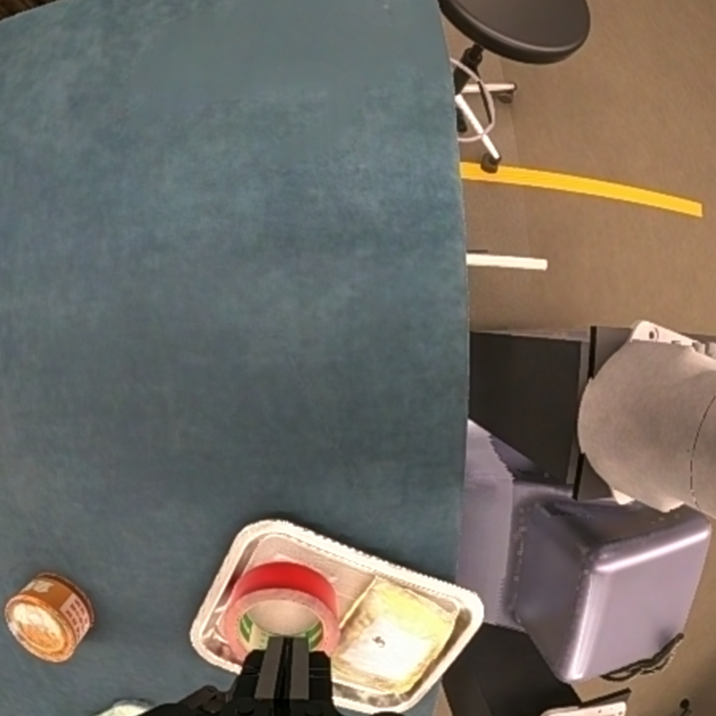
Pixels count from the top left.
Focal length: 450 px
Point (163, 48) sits 0.33 metres from the camera.
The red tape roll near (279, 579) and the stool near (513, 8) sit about 0.85 metres from each other.
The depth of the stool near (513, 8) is 0.55 metres.
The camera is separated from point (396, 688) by 0.37 metres.
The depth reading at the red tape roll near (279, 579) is 0.35 metres.
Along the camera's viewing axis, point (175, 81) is 0.34 metres out.
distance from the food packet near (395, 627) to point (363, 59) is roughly 0.52 metres
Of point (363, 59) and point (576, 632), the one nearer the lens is point (363, 59).
